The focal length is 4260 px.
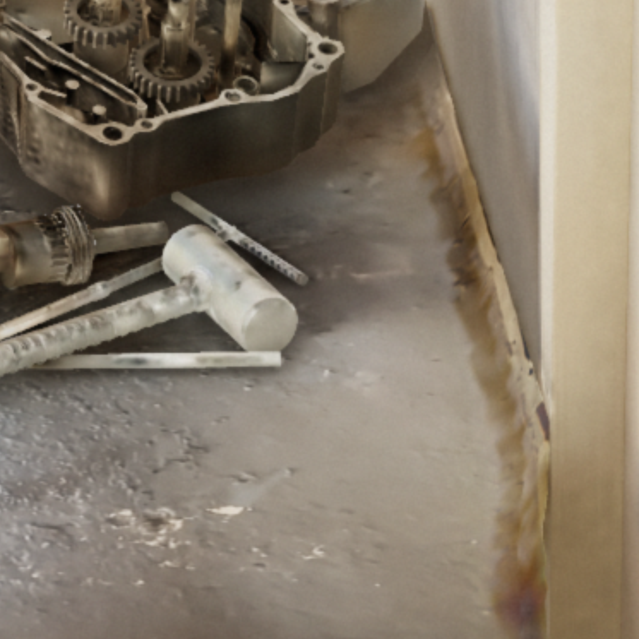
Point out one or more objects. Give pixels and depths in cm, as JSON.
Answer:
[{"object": "thin metal rod", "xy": [139, 358], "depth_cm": 248.8}, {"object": "hammer", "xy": [230, 297], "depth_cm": 249.7}, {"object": "kick start shaft", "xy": [12, 254], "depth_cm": 254.1}]

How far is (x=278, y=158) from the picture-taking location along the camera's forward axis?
265.6 centimetres

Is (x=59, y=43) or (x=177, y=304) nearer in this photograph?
(x=177, y=304)

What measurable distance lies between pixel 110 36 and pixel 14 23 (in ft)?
0.217

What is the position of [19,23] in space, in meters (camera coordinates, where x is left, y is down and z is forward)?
(0.186, -0.184, 2.647)

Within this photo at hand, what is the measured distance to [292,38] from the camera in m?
2.679

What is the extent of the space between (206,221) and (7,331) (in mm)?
184

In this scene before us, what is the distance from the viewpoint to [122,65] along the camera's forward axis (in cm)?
265.3

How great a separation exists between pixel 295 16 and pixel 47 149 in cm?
18.6

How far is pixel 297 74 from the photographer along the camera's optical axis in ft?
8.727

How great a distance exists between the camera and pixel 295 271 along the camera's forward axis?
2569 millimetres

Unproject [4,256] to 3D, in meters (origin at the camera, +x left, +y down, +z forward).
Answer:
(0.188, -0.038, 2.545)

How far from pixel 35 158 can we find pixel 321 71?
185 mm

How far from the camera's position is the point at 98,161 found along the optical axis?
258.7cm

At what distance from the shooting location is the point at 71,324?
2481mm

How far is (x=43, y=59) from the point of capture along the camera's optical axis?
8.615ft
